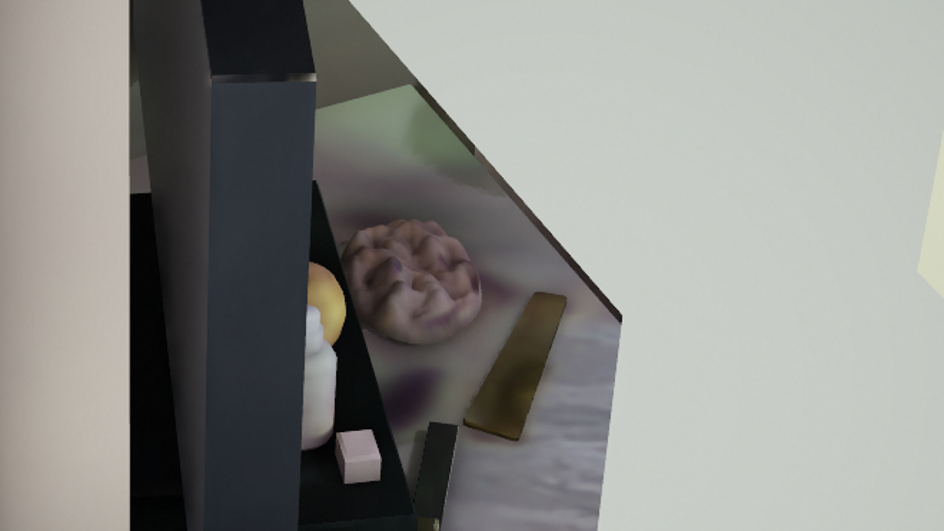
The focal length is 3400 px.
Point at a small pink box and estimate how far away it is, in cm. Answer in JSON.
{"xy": [359, 465], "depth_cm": 260.9}
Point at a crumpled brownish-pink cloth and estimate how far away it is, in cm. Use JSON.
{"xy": [425, 266], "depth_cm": 294.2}
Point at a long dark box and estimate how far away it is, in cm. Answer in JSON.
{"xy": [425, 511], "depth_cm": 271.0}
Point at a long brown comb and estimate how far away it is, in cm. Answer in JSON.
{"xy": [508, 372], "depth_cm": 286.8}
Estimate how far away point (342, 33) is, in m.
3.108
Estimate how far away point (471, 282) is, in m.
2.925
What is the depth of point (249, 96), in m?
2.070
